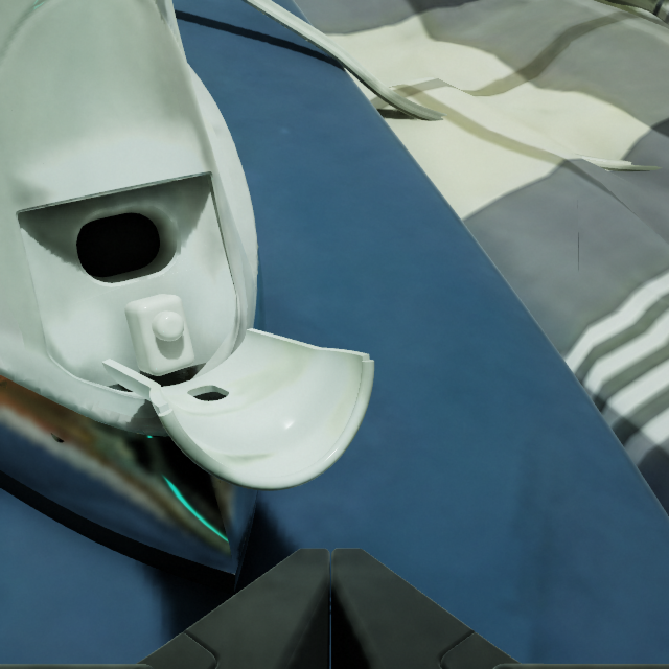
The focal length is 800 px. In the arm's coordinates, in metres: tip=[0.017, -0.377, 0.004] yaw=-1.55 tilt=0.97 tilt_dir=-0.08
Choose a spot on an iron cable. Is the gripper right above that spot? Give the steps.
Iron cable: pixel (314, 36)
Where the gripper would land: below the image
Offset right in the image ≈ -0.003 m
Offset up in the image ≈ 0.244 m
Image right, in the arm's axes = (cos(yaw), sin(yaw)) = (cos(-1.55), sin(-1.55)) = (0.021, -1.000)
Image up, in the arm's axes = (-sin(yaw), cos(yaw)) = (1.000, 0.021)
Move = offset right × image right + offset up × image up = -0.003 × (0.021, -1.000) + 0.244 × (1.000, 0.021) = (0.244, 0.008) m
Target = tip + move = (0.017, -0.377) + (0.244, 0.008) = (0.261, -0.369) m
Length of the move = √(0.244² + 0.008²) = 0.244 m
Lined up (within 0.02 m)? 0.244 ≥ 0.02, so no
